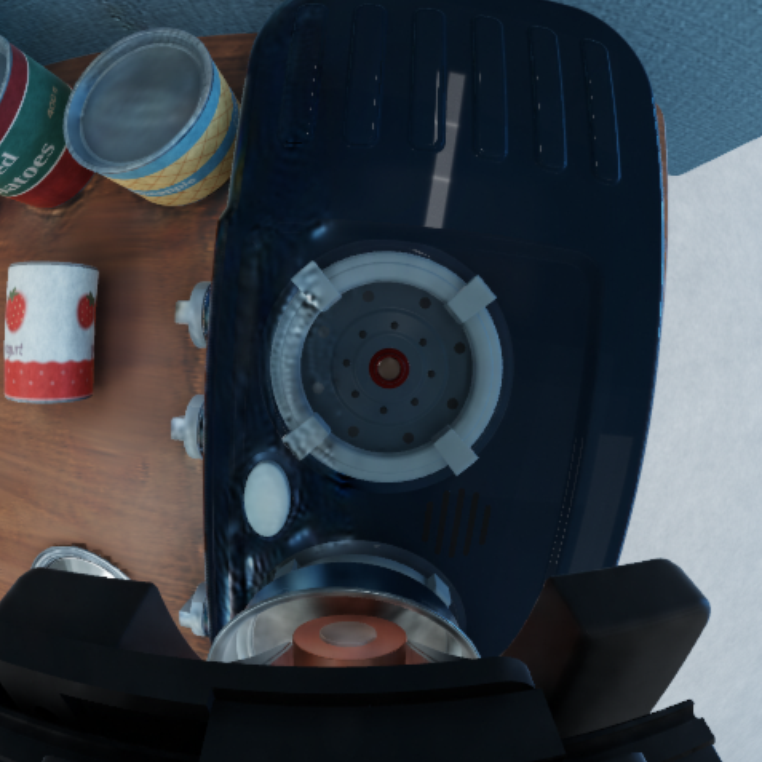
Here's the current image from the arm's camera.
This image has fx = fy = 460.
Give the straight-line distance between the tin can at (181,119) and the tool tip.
approx 200 mm
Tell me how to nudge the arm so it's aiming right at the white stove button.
The offset is 27 mm left and 34 mm up.
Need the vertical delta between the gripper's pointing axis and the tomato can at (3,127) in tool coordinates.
You need 189 mm up.
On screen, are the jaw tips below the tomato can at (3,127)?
Yes.
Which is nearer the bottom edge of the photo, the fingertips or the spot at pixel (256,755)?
The spot at pixel (256,755) is nearer the bottom of the photo than the fingertips.
